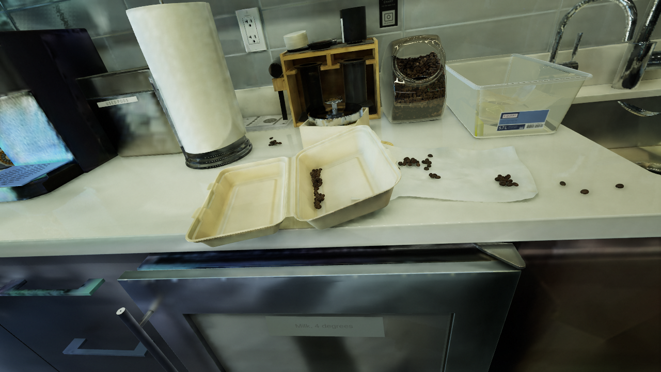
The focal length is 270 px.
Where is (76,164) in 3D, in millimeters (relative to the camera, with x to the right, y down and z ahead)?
(-643, -54, 695)

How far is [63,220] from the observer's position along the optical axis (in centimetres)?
51.9

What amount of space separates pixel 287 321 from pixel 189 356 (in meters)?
0.249

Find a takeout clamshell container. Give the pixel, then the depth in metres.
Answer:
(234,211), 0.461 metres

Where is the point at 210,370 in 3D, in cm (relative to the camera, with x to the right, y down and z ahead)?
(-25.2, 38.9, 57.9)

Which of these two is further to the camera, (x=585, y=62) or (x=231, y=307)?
(x=585, y=62)

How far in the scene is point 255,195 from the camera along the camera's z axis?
496mm

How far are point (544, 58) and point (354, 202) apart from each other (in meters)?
0.806

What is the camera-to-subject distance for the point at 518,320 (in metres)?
0.499

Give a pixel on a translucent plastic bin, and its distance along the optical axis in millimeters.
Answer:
[543, 99], 520 millimeters

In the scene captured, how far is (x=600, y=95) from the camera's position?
725mm

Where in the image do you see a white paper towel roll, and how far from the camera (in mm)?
[190, 71], 537 mm

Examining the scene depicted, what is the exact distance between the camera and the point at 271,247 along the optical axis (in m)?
0.432

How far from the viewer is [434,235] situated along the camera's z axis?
0.390 metres

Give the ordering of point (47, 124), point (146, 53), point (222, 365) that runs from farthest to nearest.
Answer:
1. point (47, 124)
2. point (222, 365)
3. point (146, 53)

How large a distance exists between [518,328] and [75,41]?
1.202 meters

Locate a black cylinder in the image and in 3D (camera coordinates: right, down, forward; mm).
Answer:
(355, 16), at (61, -420, 681)

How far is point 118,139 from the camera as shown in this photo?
749 millimetres

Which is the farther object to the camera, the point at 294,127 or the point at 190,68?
the point at 294,127

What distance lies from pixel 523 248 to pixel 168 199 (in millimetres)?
623

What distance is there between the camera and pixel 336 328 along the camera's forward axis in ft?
1.558
